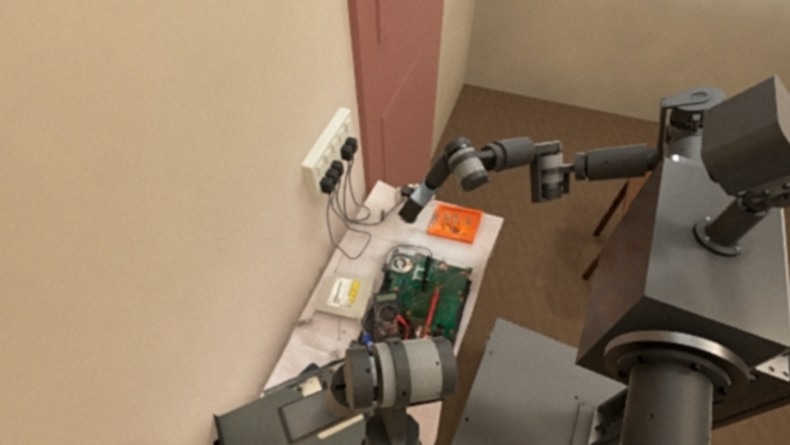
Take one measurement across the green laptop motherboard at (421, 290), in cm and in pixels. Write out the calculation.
Physical size ≈ 19.0 cm
Opposite edges: (392, 282), (461, 303)
Size in the image = √((461 - 392)² + (303 - 282)²) = 72 px
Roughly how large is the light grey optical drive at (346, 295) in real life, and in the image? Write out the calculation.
Physical size ≈ 13.0 cm
Opposite edges: (321, 290), (369, 300)
Size in the image = √((369 - 321)² + (300 - 290)²) = 49 px
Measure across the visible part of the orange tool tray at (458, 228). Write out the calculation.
Physical size ≈ 14.0 cm
Opposite edges: (432, 217), (478, 228)
Size in the image = √((478 - 432)² + (228 - 217)²) = 47 px
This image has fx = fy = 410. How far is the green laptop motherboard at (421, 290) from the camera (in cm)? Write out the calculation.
Distance from the camera = focal length × physical size / size in the image = 410 × 19.0 / 72 = 108.2 cm
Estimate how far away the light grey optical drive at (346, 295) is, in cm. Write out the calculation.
Distance from the camera = focal length × physical size / size in the image = 410 × 13.0 / 49 = 108.8 cm
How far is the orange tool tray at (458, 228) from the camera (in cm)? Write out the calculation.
Distance from the camera = focal length × physical size / size in the image = 410 × 14.0 / 47 = 122.1 cm
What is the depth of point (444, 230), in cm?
120.6
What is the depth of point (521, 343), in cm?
146.5
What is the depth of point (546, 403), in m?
1.348
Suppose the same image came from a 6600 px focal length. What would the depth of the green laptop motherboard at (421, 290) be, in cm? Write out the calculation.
Distance from the camera = focal length × physical size / size in the image = 6600 × 19.0 / 72 = 1741.7 cm
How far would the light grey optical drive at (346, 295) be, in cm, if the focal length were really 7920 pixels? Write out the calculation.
Distance from the camera = focal length × physical size / size in the image = 7920 × 13.0 / 49 = 2101.2 cm
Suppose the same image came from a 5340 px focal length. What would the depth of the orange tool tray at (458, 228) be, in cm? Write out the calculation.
Distance from the camera = focal length × physical size / size in the image = 5340 × 14.0 / 47 = 1590.6 cm
